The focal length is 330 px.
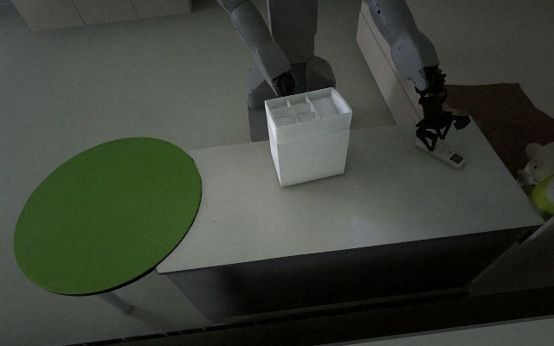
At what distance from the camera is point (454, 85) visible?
1550 mm

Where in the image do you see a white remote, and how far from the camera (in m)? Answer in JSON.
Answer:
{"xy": [447, 153], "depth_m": 1.089}

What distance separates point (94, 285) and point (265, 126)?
107.9cm

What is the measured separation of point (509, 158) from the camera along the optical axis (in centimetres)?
115.3

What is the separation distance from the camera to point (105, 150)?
4.041 ft

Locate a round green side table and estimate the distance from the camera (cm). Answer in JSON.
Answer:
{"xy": [76, 225], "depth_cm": 103.3}

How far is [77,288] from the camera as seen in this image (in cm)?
90.5

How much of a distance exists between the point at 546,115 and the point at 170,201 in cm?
157.1

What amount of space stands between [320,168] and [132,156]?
27.41 inches

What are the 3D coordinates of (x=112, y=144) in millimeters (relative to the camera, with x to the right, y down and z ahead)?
(-628, -108, 1246)

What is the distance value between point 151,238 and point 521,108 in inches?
62.59

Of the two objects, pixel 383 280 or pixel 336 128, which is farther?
pixel 383 280

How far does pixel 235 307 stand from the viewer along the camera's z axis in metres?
1.271

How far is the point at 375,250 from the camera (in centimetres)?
97.7

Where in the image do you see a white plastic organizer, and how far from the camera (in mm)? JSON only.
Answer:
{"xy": [321, 131], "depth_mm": 910}

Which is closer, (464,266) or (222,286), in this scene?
(222,286)

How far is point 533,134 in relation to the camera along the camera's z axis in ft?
4.289

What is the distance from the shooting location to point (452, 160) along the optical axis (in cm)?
107.0

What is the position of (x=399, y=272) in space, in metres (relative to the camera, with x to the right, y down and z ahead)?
(0.434, 0.355, 1.155)

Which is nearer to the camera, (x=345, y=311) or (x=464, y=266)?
(x=464, y=266)
